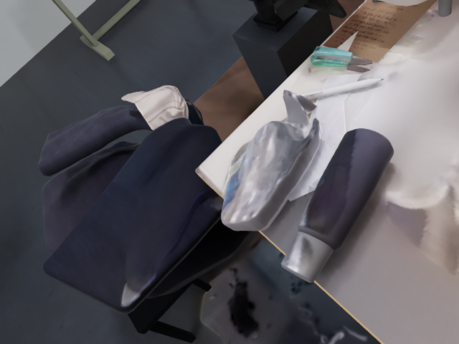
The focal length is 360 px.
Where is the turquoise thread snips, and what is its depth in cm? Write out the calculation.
Pixel: (321, 63)
Edge pixels: (311, 55), (372, 63)
Apparent span = sqrt((372 - 311)**2 + (63 - 55)**2) = 62 px
True span ~ 10.2 cm
Depth = focal length * true span / apparent span = 360 * 10.2 / 62 = 59.2 cm
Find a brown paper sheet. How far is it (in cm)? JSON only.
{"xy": [369, 23], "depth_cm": 60.2}
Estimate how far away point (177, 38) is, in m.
2.31
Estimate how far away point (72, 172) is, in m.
1.04
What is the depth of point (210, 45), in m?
2.11
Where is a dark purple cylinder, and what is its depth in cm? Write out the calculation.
Pixel: (323, 232)
Edge pixels: (297, 275), (376, 132)
Apparent span = sqrt((376 - 297)**2 + (275 - 132)**2) = 163 px
True span ~ 18.8 cm
Depth = focal length * true span / apparent span = 360 * 18.8 / 163 = 41.5 cm
